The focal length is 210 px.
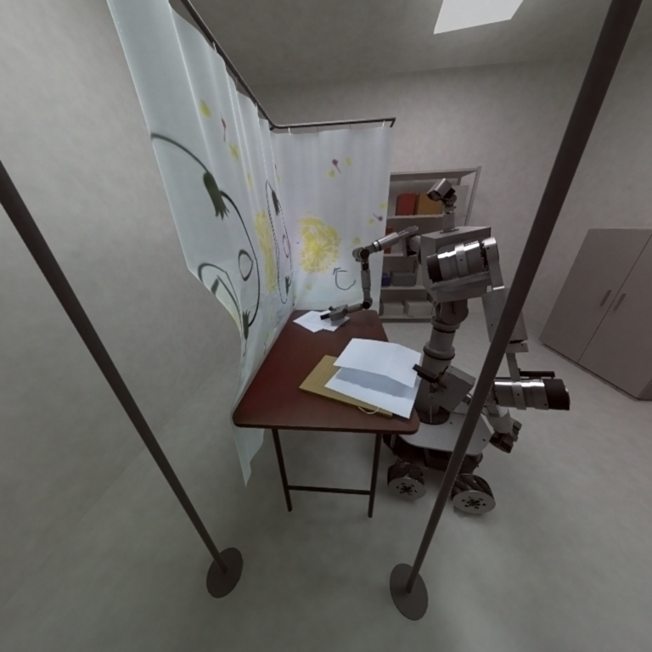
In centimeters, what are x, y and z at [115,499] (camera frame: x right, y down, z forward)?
(-112.6, 93.0, 113.0)

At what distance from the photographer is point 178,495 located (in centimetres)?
61.9

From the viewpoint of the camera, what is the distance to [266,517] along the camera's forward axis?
1040 mm

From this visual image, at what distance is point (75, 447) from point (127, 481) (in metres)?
0.359

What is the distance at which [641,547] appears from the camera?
908 millimetres

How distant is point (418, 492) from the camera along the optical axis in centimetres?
103.9

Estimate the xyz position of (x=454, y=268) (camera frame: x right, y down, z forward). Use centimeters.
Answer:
(31.8, -14.2, 52.2)

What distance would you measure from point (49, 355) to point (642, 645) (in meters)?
2.474

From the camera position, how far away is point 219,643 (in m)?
0.727

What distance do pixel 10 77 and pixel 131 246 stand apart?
0.677 m

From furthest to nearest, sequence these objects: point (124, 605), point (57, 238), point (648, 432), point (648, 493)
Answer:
point (648, 432)
point (648, 493)
point (57, 238)
point (124, 605)

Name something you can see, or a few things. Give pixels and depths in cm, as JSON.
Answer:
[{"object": "brown paper file folder", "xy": [328, 366], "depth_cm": 89.4}]

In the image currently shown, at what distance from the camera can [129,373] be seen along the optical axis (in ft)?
4.234

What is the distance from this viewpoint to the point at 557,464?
122.1cm

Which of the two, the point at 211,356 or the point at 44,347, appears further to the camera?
the point at 211,356

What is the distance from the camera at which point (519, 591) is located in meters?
0.810

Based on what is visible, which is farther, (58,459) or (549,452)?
(549,452)

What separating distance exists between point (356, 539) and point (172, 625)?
2.399 feet
